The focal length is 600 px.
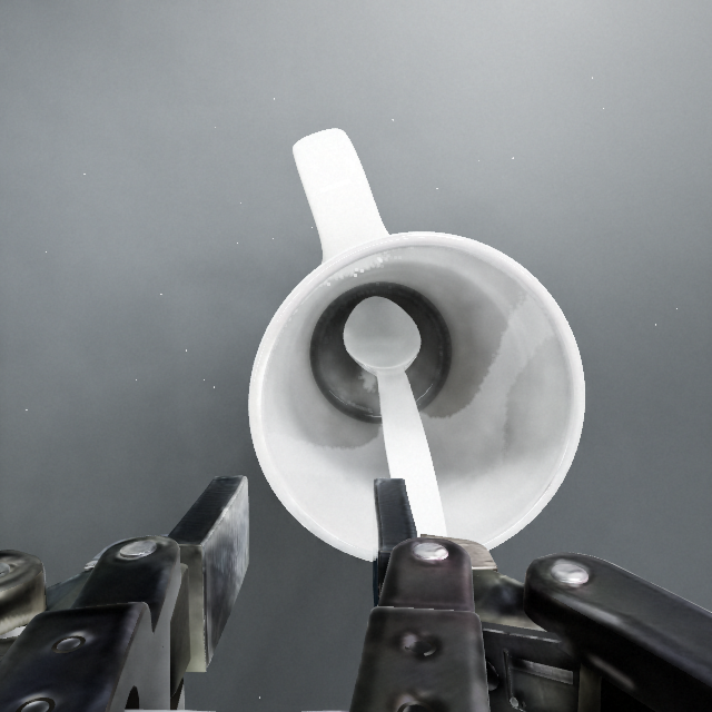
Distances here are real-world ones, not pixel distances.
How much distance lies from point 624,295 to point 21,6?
293 mm

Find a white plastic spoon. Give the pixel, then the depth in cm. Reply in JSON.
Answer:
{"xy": [372, 346], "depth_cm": 25.1}

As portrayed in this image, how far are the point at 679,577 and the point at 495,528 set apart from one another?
0.197 metres

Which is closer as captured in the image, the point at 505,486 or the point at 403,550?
the point at 403,550

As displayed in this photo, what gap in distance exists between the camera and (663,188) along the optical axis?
0.892 ft

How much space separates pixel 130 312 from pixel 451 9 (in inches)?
7.65

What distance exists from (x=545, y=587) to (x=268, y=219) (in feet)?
0.717

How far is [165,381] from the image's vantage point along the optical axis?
273mm

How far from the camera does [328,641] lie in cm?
29.0

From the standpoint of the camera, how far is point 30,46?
254 millimetres

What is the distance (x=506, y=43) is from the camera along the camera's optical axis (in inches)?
10.31

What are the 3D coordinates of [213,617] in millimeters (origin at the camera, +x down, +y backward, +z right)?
(45, -101, -24)

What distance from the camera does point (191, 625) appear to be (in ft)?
0.318

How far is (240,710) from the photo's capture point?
0.293 meters

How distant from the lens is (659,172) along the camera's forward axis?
0.271 meters

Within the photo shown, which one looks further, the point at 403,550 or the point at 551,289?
the point at 551,289

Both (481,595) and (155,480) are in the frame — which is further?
(155,480)

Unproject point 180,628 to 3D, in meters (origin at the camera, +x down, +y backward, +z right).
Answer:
(0.042, -0.091, -0.027)
